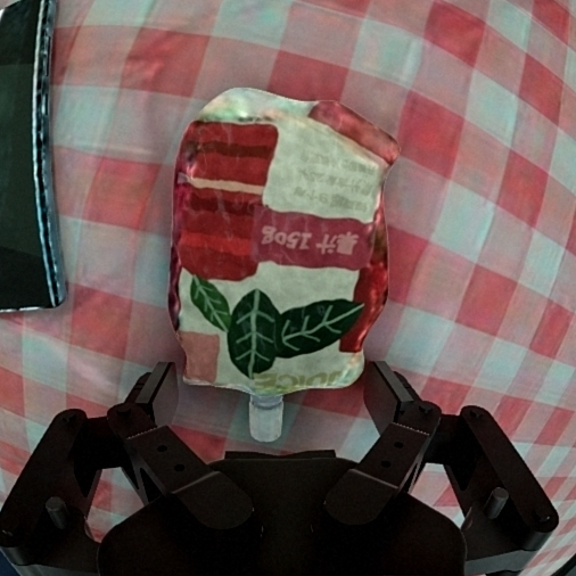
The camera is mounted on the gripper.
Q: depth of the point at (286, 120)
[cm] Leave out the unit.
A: 10.8
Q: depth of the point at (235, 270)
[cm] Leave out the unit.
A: 12.4
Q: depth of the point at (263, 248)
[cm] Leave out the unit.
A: 12.0
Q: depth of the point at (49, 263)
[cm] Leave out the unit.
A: 12.7
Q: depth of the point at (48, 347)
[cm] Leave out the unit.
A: 14.6
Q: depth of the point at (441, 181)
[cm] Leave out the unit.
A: 14.3
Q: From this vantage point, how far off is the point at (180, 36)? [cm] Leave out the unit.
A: 11.8
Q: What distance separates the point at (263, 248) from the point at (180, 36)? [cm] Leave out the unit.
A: 10.2
